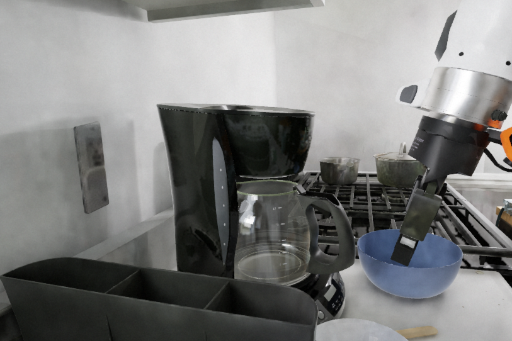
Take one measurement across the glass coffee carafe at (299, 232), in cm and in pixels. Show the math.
Actual size ≈ 15.6 cm
Endpoints: (238, 231), (353, 234)
Size in pixels = √((353 - 238)² + (234 - 231)²) = 115 px
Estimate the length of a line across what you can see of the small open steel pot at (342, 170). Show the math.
Actual size ≈ 13.4 cm
Endpoints: (320, 170), (358, 170)
Size in pixels = 358 - 320 = 38 px
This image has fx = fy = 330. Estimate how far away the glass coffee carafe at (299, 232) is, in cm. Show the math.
Distance = focal length × actual size / size in pixels = 330 × 15.6 / 115 = 44.8 cm
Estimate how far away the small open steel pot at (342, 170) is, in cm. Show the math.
Distance = focal length × actual size / size in pixels = 330 × 13.4 / 38 = 116.4 cm
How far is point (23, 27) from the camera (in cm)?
39.5
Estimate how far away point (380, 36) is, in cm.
134.1
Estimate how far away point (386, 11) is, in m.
1.317
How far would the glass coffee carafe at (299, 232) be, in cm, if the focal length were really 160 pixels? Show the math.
Distance = focal length × actual size / size in pixels = 160 × 15.6 / 115 = 21.7 cm
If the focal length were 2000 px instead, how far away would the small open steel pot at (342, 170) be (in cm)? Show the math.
Distance = focal length × actual size / size in pixels = 2000 × 13.4 / 38 = 705.3 cm
